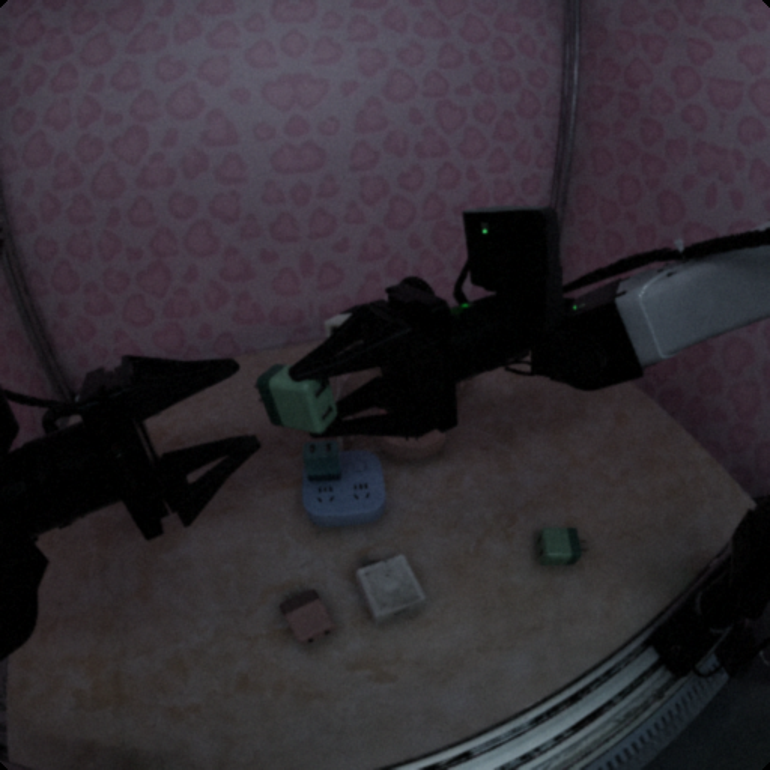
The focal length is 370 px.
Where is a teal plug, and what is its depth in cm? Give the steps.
Position in the image: (316, 463)
Edge pixels: (304, 462), (339, 460)
Apparent size = sqrt((339 - 304)^2 + (462 - 460)^2) = 35 px
Actual size: about 4.1 cm
Depth = focal length * actual size / apparent size = 370 * 4.1 / 35 = 43.3 cm
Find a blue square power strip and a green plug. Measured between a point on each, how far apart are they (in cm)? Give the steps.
Blue square power strip: at (367, 504), depth: about 40.5 cm
Green plug: at (277, 388), depth: about 23.6 cm
Gap across the image: about 14.2 cm
Depth gap = 40.5 - 23.6 = 16.9 cm
Distance = sqrt(gap across the image^2 + depth gap^2) = sqrt(14.2^2 + 16.9^2) = 22.1 cm
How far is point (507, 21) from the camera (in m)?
0.484
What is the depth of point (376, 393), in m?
0.285
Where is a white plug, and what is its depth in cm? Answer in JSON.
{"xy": [378, 587], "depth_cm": 32.4}
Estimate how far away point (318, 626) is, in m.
0.293
